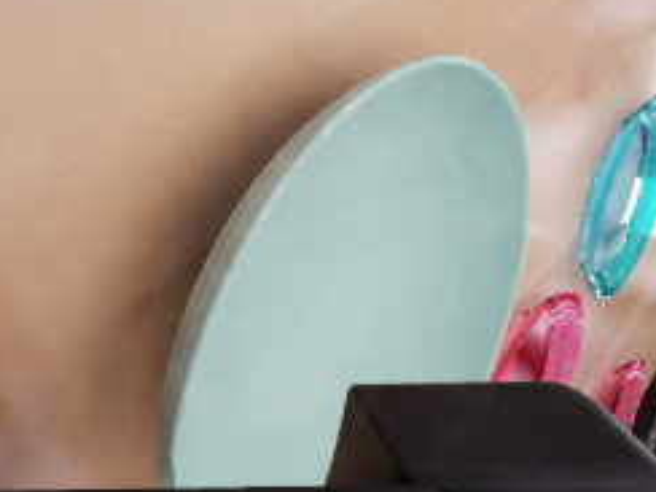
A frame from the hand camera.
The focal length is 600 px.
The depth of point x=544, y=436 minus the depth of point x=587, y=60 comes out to -13.5 inches.
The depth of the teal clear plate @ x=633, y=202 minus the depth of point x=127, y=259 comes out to 16.4 inches.
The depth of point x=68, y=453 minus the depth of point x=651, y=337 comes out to -27.0 inches.
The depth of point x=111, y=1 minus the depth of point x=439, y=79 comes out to -3.3 inches.
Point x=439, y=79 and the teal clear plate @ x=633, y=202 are 16.2 inches apart.
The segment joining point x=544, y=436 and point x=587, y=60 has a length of 15.2 inches.
